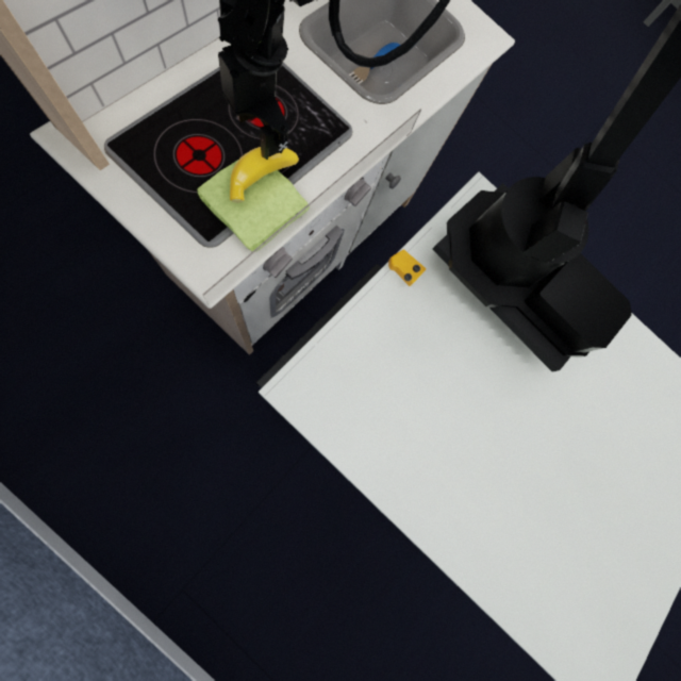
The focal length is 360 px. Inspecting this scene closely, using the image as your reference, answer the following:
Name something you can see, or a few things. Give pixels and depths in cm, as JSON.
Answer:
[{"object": "oven door", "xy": [326, 242], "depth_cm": 64.5}, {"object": "yellow banana", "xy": [248, 176], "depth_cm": 45.7}]

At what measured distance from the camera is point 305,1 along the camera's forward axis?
0.250 meters

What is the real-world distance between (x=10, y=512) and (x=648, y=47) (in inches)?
103.19

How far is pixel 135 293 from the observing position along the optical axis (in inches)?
37.39

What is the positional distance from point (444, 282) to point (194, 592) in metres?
0.871

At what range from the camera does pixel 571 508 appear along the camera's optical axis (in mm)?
465

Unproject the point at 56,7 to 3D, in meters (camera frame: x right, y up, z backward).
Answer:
(-0.291, 0.341, -0.374)

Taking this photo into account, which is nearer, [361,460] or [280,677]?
[361,460]

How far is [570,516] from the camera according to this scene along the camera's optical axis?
46.2 cm

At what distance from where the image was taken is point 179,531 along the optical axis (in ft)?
2.791

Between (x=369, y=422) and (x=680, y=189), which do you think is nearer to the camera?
(x=369, y=422)

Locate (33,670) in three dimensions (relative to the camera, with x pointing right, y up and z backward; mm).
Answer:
(-455, -490, -541)

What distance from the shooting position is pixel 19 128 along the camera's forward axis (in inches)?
39.04

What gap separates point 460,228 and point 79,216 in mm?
1006

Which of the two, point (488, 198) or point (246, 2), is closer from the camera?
point (246, 2)

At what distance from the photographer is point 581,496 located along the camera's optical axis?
0.470 metres

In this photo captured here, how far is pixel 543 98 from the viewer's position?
134.3 cm

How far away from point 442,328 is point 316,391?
188mm
